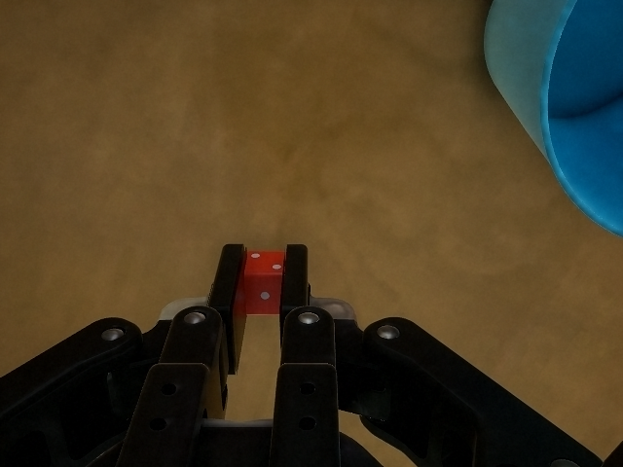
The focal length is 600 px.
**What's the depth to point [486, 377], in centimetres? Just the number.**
12.4

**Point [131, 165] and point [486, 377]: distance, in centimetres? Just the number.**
14.4

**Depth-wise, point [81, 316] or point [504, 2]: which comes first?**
point [504, 2]

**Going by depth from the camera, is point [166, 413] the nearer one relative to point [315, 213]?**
yes

